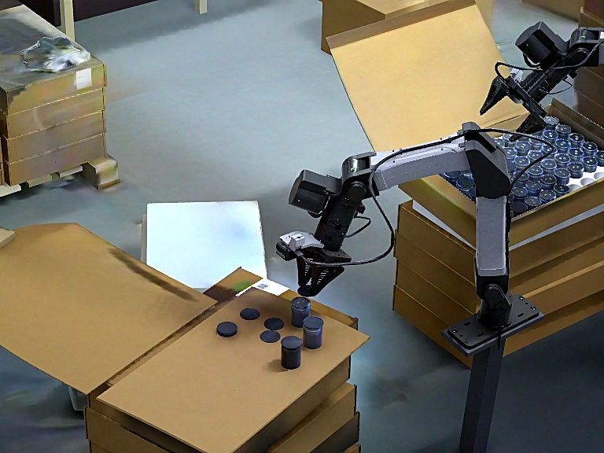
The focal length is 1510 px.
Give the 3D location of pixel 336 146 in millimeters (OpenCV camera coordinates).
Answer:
(101, -235, 4443)

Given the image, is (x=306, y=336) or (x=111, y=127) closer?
(x=306, y=336)

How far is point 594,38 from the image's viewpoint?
3165mm

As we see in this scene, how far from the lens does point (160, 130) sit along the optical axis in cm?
450.4

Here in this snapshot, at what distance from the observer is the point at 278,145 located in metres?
4.44

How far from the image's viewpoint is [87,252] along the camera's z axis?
3122 millimetres

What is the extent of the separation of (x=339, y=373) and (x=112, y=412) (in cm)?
48.8

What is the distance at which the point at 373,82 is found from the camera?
358.8 centimetres

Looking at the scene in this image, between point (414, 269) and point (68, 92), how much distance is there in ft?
3.63

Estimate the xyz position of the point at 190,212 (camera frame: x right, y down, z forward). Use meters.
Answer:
(-0.281, -0.035, 3.810)

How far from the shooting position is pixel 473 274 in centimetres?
341.5

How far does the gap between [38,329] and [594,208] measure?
4.460 feet

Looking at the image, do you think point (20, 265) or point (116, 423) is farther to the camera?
point (20, 265)

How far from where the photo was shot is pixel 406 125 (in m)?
3.59

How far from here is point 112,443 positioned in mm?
2892

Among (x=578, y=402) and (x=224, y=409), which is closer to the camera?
(x=224, y=409)

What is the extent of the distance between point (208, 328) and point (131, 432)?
0.26 meters
